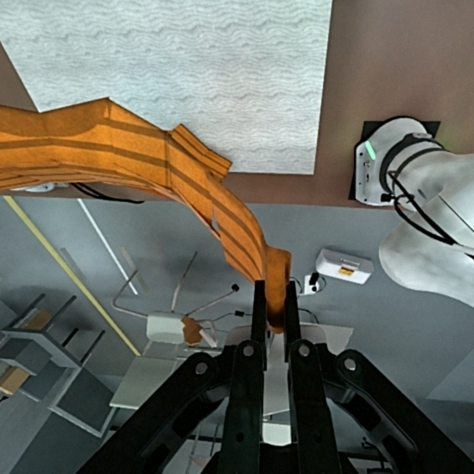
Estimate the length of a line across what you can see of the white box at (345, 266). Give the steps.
Real span ≈ 38.9 cm
Opposite edges: (317, 259), (371, 273)
Span in the image = sqrt((371 - 317)^2 + (273 - 259)^2) = 56 px
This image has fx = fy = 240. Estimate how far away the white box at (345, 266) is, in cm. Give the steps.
Distance = focal length * real span / span in the image = 240 * 38.9 / 56 = 166.7 cm
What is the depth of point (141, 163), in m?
0.249
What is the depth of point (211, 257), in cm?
189.3
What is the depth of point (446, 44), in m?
0.472
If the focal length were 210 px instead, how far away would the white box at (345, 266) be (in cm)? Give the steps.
Distance = focal length * real span / span in the image = 210 * 38.9 / 56 = 145.9 cm
